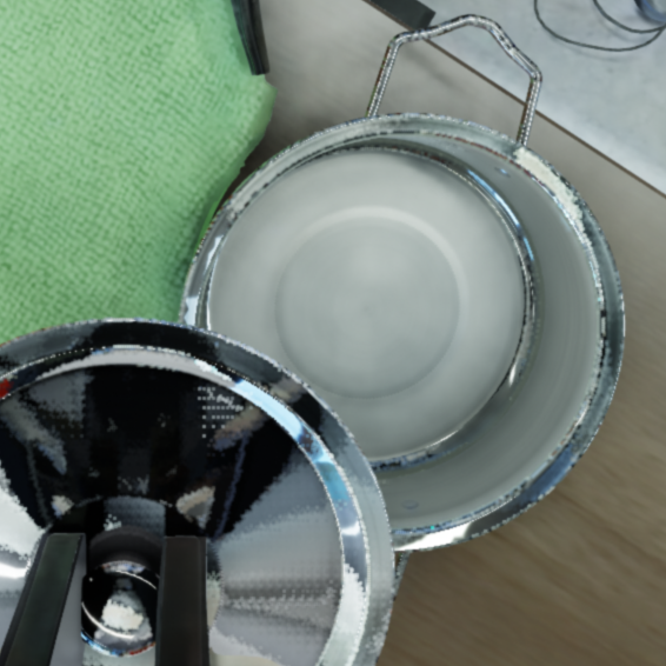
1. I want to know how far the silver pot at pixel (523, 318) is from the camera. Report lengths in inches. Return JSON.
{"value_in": 8.3}
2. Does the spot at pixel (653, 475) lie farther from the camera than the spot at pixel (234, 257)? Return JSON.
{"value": true}
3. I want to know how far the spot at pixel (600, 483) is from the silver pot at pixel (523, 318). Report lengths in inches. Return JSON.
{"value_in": 2.0}
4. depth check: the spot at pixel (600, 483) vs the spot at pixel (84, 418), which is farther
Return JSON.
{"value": "spot at pixel (600, 483)"}
